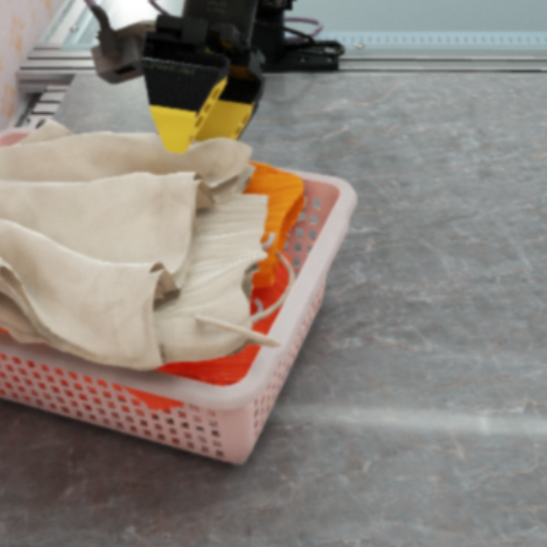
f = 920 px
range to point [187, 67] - 25.6 in
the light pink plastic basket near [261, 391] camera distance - 22.7 in
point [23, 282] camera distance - 23.1 in
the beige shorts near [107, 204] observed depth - 25.4 in
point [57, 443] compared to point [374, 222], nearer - Point [57, 443]
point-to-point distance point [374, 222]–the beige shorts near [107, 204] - 12.7 in
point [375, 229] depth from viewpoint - 34.5 in
